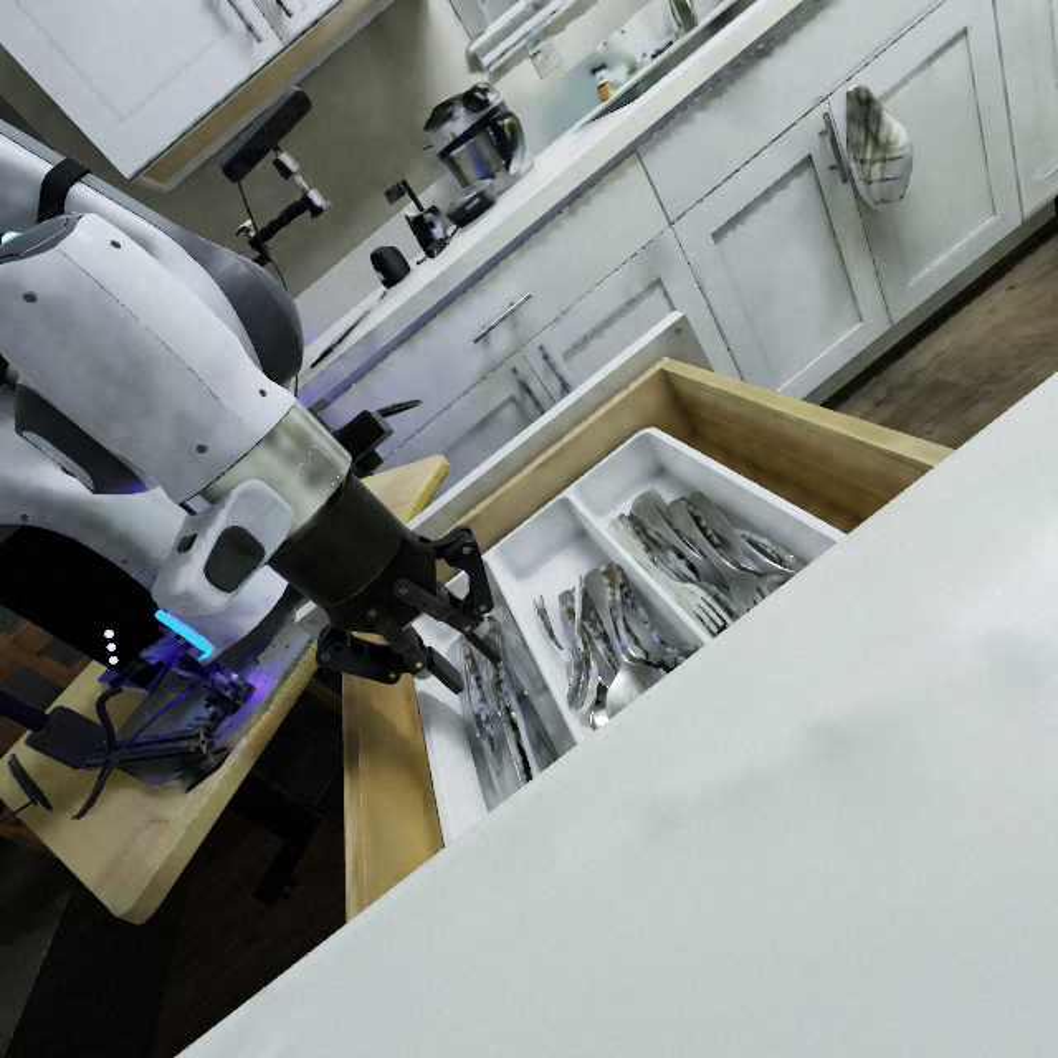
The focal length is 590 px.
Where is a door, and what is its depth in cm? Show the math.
Pixel: (933, 232)
Opposite edges: (902, 35), (971, 262)
Size in pixels = sqrt((971 - 902)**2 + (262 - 35)**2) = 237 px
Real size ~ 56.7 cm
Distance = focal length * real size / size in pixels = 590 * 56.7 / 237 = 141.2 cm
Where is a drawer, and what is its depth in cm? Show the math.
Pixel: (463, 334)
Opposite edges: (476, 282), (525, 342)
Size in pixels = sqrt((525 - 476)**2 + (342 - 282)**2) = 77 px
Real size ~ 15.6 cm
Distance = focal length * real size / size in pixels = 590 * 15.6 / 77 = 119.5 cm
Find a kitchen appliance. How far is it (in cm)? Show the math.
Pixel: (471, 121)
Opposite edges: (446, 166), (515, 114)
Size in pixels = sqrt((515 - 446)**2 + (166 - 114)**2) = 86 px
Real size ~ 20.9 cm
Distance = focal length * real size / size in pixels = 590 * 20.9 / 86 = 143.4 cm
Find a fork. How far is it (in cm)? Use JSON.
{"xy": [749, 551], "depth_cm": 39.2}
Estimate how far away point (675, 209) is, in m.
1.233
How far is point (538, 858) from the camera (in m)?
0.161
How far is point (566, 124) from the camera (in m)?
1.657
